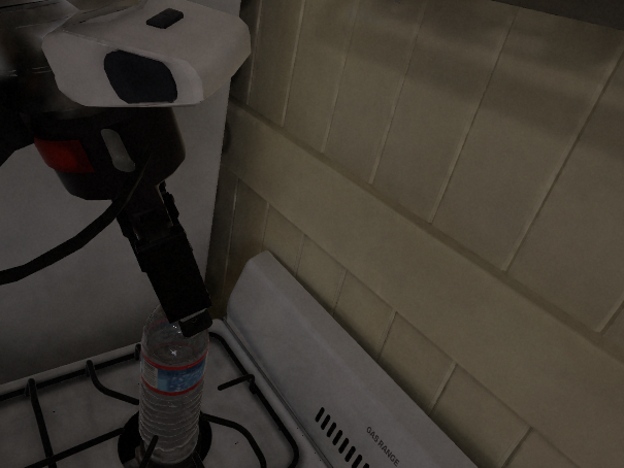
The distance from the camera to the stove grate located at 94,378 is 0.497 m.
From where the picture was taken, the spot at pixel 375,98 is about 0.452 m away.
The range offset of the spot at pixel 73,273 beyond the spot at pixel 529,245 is 0.175 m.
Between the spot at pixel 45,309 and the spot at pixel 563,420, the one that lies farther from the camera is the spot at pixel 45,309.
